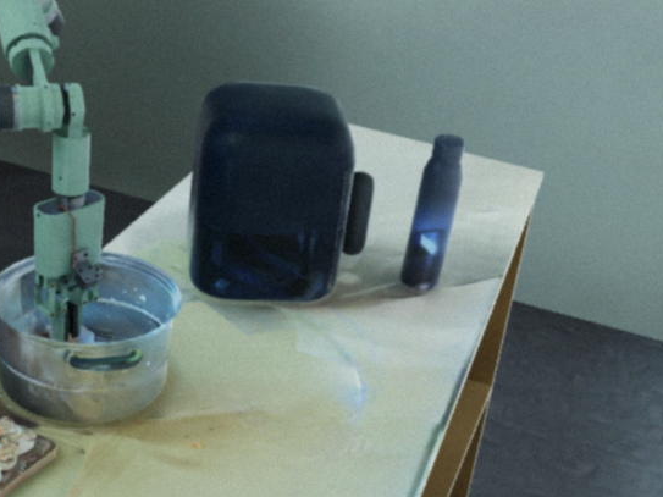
Question: will need to grip the dark blue flask, how wide is it
(in feet) Reply in plain English.
Answer: From the image, the width of the dark blue flask is estimated at 0.2 ft.

Question: Let me know the depth of the dark blue flask. (in feet) Reply in plain English.
Answer: The dark blue flask lies at roughly 7.0 ft from the camera.

Question: Edge to edge, how wide is the dark blue appliance? (in feet) Reply in plain English.
Answer: From the image, the width of the dark blue appliance is estimated at 1.0 ft.

Question: Report the longest visible dimension of the dark blue flask. (in feet) Reply in plain English.
Answer: The overall length of the dark blue flask works out to 0.9 ft.

Question: What is the depth value of the brown cutting board @ 31,457? (in feet) Reply in plain English.
Answer: The brown cutting board @ 31,457 lies at roughly 5.2 ft from the camera.

Question: distance from camera to the dark blue appliance? (in feet) Reply in plain English.
Answer: The dark blue appliance is at a depth of 6.5 ft.

